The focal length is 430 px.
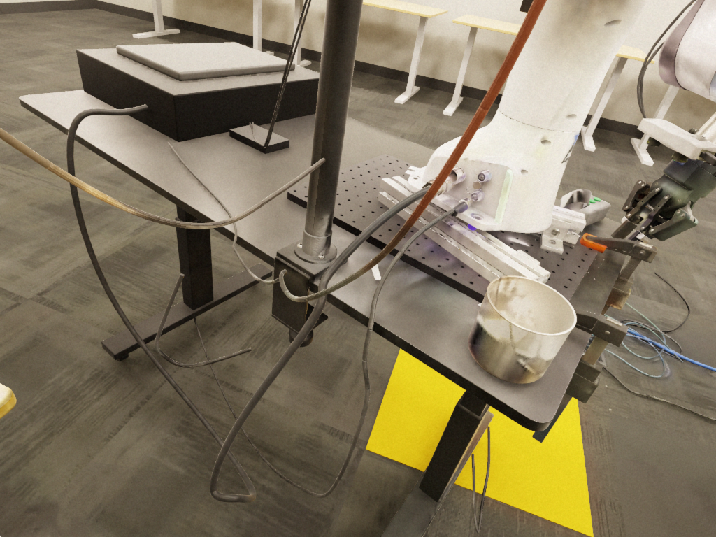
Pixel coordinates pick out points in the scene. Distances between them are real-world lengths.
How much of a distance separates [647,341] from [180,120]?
6.045 ft

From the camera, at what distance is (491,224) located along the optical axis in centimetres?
59.6

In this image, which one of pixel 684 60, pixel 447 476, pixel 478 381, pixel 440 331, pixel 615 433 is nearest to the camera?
pixel 478 381

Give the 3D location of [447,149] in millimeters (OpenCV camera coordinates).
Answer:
(130, -173, 634)

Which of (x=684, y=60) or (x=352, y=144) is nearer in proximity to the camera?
(x=684, y=60)

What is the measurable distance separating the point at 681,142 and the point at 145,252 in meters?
1.73

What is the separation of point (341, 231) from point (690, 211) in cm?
53.7

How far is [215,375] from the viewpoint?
1272mm

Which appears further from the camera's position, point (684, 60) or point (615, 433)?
point (615, 433)

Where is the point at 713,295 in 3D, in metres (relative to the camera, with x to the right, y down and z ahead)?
(1.713, 0.130, 2.091)

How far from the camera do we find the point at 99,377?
49.47 inches

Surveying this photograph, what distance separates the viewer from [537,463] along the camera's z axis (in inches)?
48.32

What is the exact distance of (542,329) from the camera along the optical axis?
0.50 meters

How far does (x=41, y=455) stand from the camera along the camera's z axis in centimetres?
105.9

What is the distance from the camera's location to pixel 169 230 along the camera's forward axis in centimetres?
188.9

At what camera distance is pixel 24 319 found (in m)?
1.39

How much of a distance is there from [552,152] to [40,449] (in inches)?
51.08
